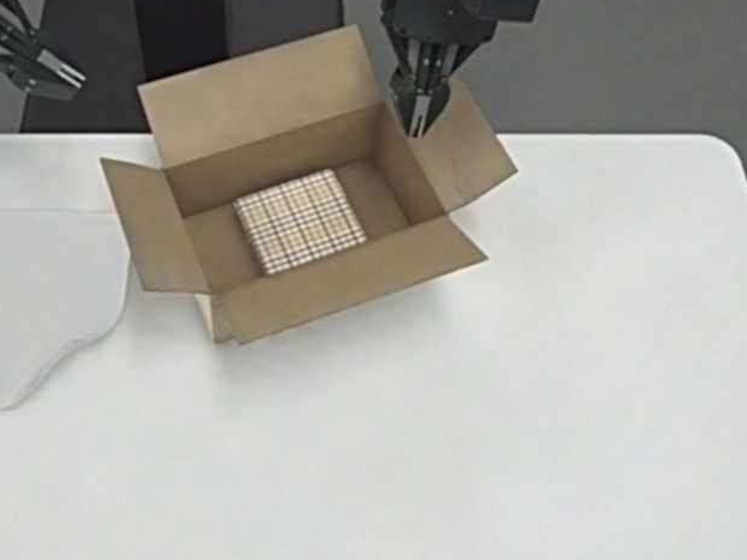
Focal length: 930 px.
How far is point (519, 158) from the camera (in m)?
0.96
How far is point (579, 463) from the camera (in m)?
0.80
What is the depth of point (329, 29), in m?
1.76
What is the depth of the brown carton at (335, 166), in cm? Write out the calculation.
Physical size ~ 33.1 cm
Endpoints: (126, 237), (485, 117)
Size in the image = sqrt((485 - 126)**2 + (237 - 117)**2) = 379 px
Depth = focal length * physical size / size in the image = 930 * 33.1 / 379 = 81.2 cm
